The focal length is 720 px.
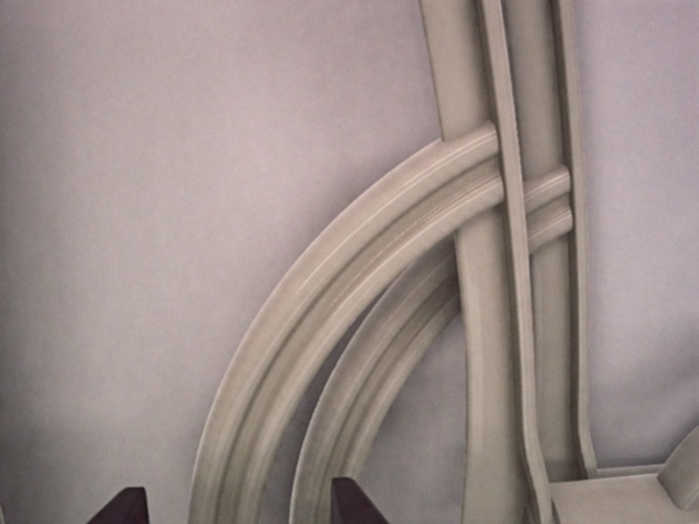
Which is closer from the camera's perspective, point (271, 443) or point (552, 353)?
point (271, 443)

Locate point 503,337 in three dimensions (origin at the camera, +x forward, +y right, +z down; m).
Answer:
(0.096, 0.020, 0.010)

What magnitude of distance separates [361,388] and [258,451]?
0.02m

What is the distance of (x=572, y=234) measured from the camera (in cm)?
10.5

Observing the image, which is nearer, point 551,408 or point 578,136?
point 578,136

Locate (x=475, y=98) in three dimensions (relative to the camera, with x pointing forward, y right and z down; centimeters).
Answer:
(8.4, 1.5, -1.9)

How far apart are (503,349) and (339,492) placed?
2.9 centimetres

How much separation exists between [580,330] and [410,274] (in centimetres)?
2.8

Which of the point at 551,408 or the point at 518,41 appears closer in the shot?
the point at 518,41

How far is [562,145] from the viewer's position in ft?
0.33

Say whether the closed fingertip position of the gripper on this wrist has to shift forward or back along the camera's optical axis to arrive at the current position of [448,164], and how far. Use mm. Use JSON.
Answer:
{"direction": "back", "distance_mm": 22}

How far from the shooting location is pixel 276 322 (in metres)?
0.09

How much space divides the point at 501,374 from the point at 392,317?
0.68 inches

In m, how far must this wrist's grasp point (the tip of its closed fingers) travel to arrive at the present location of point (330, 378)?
0.02

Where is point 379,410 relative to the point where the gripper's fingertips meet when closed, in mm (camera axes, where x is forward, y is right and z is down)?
(5, 20, -14)

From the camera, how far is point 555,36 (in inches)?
3.74

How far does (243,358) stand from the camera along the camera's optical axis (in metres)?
0.09

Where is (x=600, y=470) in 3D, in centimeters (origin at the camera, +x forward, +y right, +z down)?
(13.1, 4.5, 3.8)

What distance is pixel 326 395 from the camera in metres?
0.11

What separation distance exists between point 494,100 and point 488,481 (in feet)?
0.18

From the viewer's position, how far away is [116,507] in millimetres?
92

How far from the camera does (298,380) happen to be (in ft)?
0.30

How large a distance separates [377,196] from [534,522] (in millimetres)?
55

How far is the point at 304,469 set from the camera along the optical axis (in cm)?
11.3
